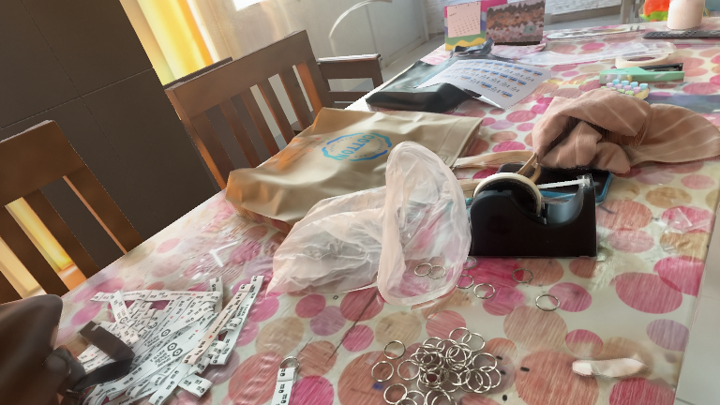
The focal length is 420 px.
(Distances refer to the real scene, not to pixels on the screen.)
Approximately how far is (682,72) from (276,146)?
0.903m

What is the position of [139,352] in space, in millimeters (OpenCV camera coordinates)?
(-295, 200, 560)

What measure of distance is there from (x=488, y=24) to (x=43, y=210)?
125.0cm

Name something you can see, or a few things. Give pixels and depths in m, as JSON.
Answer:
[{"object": "translucent plastic bag", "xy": [364, 247], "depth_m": 0.517}, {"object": "black tape dispenser", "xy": [547, 228], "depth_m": 0.514}, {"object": "crumpled pink-brown cloth", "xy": [628, 124], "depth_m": 0.607}, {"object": "wooden chair", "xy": [260, 62], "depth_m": 1.020}]

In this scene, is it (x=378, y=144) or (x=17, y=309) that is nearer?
(x=17, y=309)

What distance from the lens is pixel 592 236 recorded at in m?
0.500

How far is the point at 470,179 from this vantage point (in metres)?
0.709

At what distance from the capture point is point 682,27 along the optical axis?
41.56 inches

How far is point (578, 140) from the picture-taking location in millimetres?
612

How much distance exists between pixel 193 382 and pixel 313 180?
371mm

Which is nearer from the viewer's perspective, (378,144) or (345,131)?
(378,144)

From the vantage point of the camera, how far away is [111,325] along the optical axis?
633 mm

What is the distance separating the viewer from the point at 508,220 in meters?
0.526

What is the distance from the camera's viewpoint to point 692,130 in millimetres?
630

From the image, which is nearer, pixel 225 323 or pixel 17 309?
pixel 17 309

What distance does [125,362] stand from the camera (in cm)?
53.6

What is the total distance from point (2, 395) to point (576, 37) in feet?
4.545

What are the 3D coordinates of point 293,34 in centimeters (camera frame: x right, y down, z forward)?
(-17.2, -43.7, 108.8)
